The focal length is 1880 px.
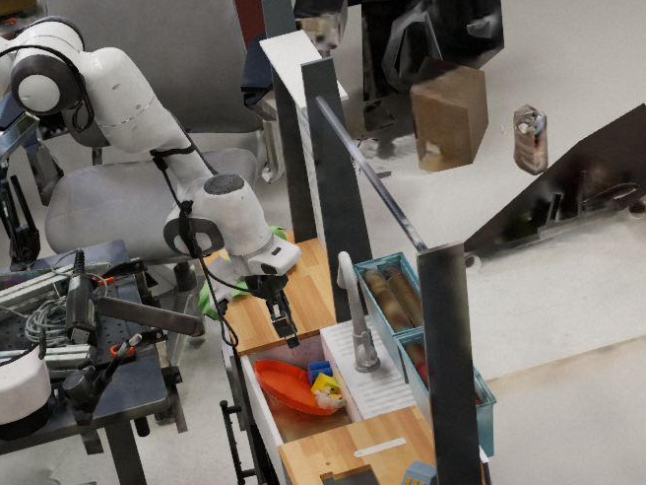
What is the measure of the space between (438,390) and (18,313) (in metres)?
0.972

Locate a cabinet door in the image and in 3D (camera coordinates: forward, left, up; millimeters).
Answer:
[237,392], at (3675, 167, -294)

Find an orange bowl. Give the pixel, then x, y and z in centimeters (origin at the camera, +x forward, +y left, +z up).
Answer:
(297, 386), at (360.1, 4.8, -27.7)

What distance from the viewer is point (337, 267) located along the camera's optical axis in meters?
3.581

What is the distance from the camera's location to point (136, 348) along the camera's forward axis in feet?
11.132

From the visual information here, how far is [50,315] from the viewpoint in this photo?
11.641 ft

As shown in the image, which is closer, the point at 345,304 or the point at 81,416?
the point at 81,416

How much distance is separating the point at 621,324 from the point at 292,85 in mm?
1379

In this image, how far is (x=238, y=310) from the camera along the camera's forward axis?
147.42 inches

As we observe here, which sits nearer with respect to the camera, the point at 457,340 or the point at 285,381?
the point at 457,340

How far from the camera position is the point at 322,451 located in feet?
10.812

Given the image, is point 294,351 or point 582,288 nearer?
point 294,351

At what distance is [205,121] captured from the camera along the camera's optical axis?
15.295 ft

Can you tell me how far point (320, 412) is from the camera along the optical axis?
350.1 centimetres

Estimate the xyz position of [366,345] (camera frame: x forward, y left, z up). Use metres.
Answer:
(3.413, -0.080, -0.187)

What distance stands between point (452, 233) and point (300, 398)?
1563mm

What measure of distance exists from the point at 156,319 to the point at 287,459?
16.10 inches

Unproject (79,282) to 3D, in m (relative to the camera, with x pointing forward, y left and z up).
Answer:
(3.507, 0.455, -0.074)

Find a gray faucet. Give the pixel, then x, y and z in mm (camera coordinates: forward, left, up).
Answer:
(348, 281), at (3403, -46, -71)

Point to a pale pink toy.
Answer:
(322, 396)

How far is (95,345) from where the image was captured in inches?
134.78
